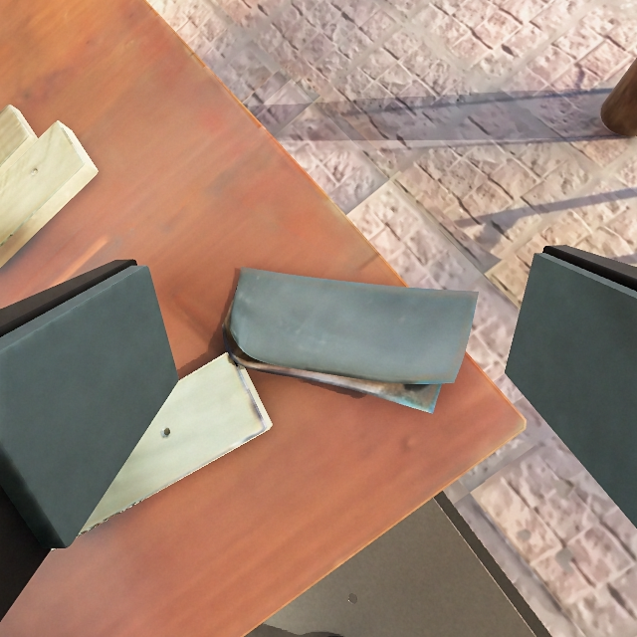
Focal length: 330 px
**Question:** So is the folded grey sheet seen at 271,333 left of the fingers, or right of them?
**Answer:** Left.

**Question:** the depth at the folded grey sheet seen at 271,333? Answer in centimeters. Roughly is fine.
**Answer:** 17 centimeters.

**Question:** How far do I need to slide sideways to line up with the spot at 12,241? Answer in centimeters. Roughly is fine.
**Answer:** 23 centimeters left.

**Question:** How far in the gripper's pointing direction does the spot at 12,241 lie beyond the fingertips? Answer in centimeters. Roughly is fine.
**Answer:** 17 centimeters.

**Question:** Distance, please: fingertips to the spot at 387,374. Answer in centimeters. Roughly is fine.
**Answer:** 8 centimeters.

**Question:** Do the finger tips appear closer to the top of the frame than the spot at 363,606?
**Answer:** Yes.

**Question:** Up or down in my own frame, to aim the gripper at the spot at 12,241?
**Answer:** Down.

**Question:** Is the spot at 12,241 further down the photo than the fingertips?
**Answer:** No.

